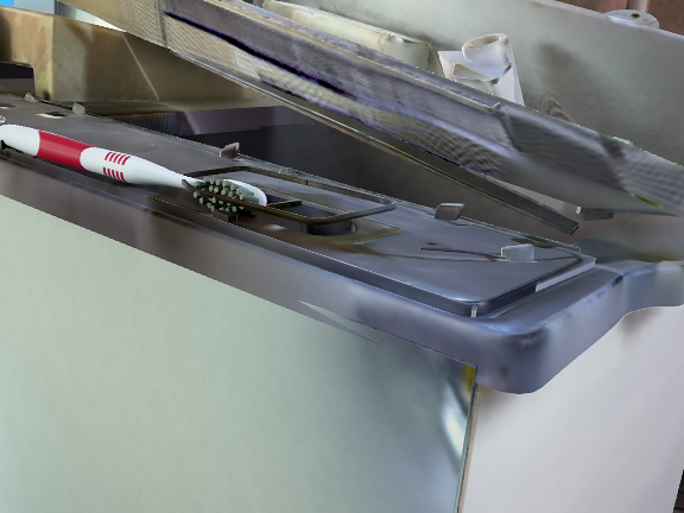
what is distance of the point at (151,84) to the camera
Answer in inches. Tell me briefly. Answer: I'd say 25.7in.
In terms of distance to the camera, which is greater: the point at (304,109) or the point at (100,344)? Tell me briefly. Answer: the point at (304,109)
The point at (561,292) and the point at (499,99): which is further from the camera? Tell me briefly. Answer: Farther: the point at (499,99)
How far away does the point at (296,344) sit from the point where this was shot in inches? Tell me briefly. Answer: Approximately 12.8in.
what depth is the point at (235,477) at
Answer in inches. Tell me briefly. Answer: Around 14.3in.
Estimate the real-world distance between the point at (296,344) and the point at (100,344). Answer in inches. Tell me briefly. Answer: Straight line: 5.1in.
